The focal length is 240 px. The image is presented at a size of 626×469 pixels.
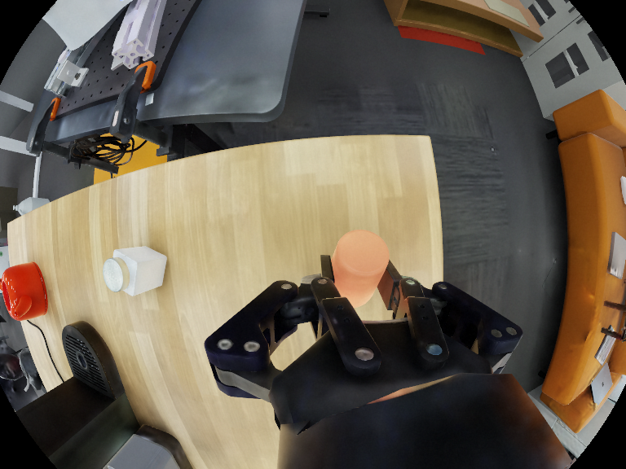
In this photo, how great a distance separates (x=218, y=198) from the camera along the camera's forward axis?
8.59 inches

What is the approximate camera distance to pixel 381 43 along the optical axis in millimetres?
919

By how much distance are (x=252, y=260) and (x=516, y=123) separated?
1.548 metres

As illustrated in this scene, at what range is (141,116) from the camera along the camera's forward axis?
0.209 metres

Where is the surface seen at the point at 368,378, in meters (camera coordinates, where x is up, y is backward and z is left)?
(-0.046, -0.065, -0.017)

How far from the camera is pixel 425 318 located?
0.087m

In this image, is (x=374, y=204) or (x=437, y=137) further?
(x=437, y=137)

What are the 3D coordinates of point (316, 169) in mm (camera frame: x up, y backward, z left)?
(60, -215, -3)

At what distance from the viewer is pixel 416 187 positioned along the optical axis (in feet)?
0.699

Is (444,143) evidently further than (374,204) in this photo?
Yes

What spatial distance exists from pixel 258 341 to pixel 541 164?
5.472 feet

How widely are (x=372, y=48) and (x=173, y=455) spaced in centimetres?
154.2

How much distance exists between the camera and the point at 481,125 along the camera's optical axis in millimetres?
919

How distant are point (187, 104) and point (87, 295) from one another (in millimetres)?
298

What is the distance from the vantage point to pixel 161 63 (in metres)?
0.194

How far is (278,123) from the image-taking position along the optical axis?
94.6 cm

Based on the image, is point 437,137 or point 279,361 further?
point 437,137
